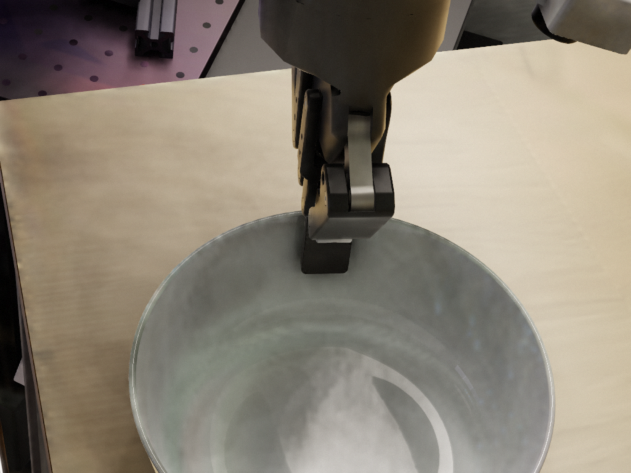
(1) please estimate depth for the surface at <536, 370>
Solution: Approximately 67.3 centimeters.
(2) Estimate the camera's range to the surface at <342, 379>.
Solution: 72.8 centimeters from the camera.
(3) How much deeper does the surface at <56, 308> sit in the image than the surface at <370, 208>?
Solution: Depth difference is 12.6 centimeters.
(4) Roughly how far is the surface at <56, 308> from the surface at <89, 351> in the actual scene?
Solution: The distance is about 2.9 centimeters.
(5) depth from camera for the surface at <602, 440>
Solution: It's roughly 73.0 centimeters from the lens.
